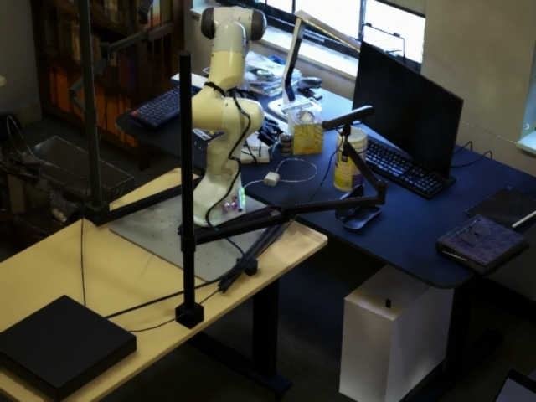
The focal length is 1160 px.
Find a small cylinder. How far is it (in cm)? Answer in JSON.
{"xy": [288, 136], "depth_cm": 427.1}
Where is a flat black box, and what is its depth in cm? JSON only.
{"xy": [42, 341], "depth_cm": 323.3}
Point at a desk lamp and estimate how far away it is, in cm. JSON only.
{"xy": [312, 21], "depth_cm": 438.7}
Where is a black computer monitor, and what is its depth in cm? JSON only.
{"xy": [404, 90], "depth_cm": 409.2}
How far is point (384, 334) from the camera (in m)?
3.988
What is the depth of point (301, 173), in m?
4.203
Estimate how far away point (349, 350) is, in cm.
413.0
